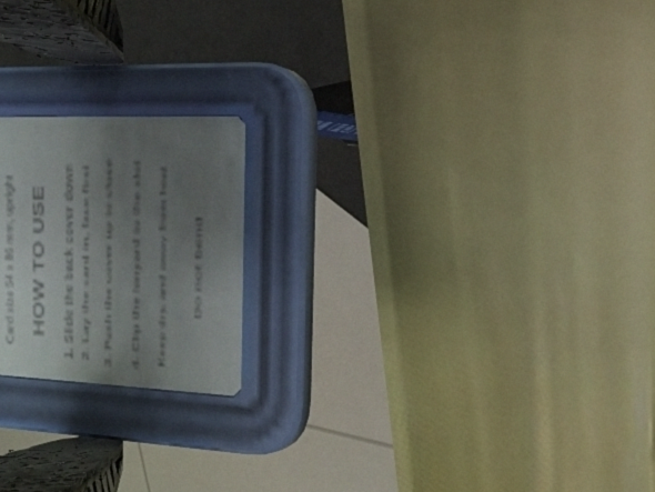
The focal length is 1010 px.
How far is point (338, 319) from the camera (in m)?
1.329
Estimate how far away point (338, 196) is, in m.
0.860
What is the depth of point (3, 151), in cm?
19.2
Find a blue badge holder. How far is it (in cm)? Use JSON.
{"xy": [58, 244], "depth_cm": 19.0}
